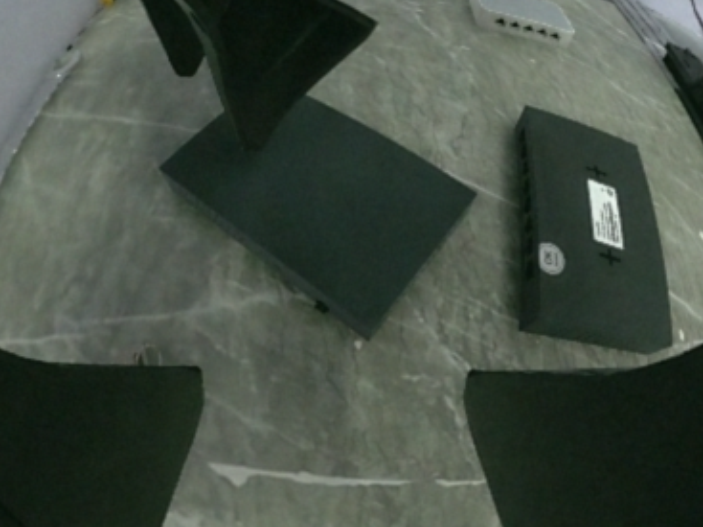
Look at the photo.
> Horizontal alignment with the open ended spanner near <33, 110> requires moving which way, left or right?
left
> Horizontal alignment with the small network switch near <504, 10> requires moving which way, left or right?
right
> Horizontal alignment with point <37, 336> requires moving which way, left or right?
left
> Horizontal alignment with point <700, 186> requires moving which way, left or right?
right
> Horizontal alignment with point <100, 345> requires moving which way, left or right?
left
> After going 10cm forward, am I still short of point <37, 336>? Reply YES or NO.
NO
